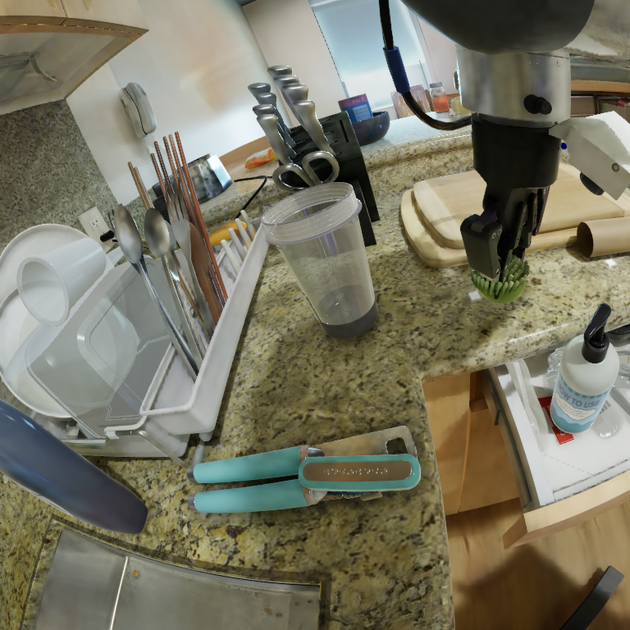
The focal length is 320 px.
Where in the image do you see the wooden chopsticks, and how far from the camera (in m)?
(191, 185), 0.330 m

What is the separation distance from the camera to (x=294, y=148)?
459 millimetres

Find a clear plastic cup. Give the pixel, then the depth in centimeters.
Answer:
[333,231], 28.3 centimeters

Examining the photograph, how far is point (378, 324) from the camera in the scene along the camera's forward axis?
1.224 ft

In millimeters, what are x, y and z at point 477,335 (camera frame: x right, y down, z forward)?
(170, 22, 305)

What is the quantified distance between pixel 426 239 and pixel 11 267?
626 millimetres

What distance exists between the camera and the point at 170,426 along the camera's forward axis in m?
0.255

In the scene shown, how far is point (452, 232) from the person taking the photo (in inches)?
16.16

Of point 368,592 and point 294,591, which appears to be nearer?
point 368,592

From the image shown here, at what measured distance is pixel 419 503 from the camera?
0.203 m

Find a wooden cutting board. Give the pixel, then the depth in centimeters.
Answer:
(422, 243), 44.7 centimeters

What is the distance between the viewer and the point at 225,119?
156.3 cm

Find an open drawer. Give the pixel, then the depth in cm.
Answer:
(576, 474), 24.4 cm

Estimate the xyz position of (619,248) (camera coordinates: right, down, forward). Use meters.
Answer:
(0.402, -0.088, 0.278)

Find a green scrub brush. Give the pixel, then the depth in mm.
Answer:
(516,285), 262 mm

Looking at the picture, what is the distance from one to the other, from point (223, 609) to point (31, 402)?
0.361 meters

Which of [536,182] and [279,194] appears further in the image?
[279,194]

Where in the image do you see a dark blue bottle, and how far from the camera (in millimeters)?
[22, 464], 154 millimeters

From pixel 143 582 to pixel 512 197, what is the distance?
0.667 m

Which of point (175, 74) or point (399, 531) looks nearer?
point (399, 531)

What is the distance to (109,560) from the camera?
32.4 centimetres

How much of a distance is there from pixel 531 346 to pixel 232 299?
1.093 feet

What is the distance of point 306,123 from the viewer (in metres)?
0.359
